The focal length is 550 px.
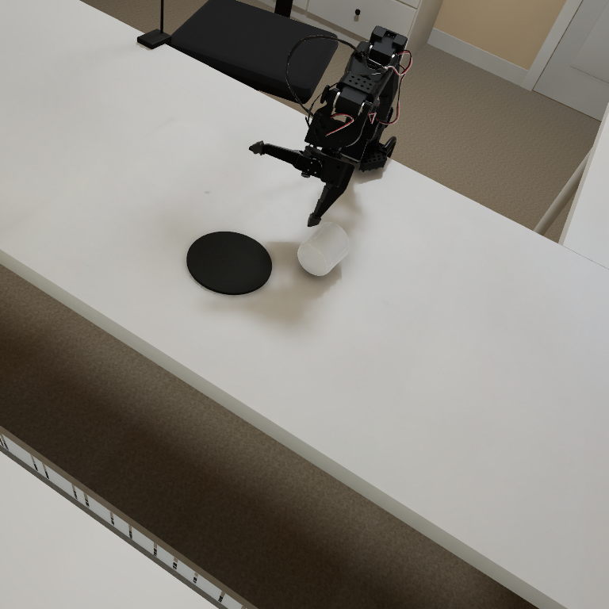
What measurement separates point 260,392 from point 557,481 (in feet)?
1.240

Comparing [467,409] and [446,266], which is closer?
[467,409]

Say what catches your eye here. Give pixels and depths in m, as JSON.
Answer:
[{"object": "white cup", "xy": [330, 240], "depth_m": 0.776}]

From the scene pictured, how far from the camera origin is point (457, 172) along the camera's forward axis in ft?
8.036

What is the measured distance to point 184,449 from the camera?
137.3 centimetres

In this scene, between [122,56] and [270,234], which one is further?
[122,56]

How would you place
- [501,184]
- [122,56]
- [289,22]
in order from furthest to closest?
[501,184] → [289,22] → [122,56]

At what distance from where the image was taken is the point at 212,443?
1.398m

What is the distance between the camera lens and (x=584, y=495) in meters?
0.670

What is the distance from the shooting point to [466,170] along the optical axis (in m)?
2.479

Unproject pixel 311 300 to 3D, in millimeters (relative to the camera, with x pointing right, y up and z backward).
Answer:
(9, 5, -777)

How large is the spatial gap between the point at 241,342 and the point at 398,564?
0.877m

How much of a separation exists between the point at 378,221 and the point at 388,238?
4.0 cm

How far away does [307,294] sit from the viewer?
78.3 cm

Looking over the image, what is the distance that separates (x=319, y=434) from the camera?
0.645 metres

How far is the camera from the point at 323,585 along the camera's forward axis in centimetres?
124.0

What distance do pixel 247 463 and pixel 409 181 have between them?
2.620ft

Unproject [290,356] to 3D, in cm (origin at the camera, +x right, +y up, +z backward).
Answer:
(-1.8, -6.7, -70.8)
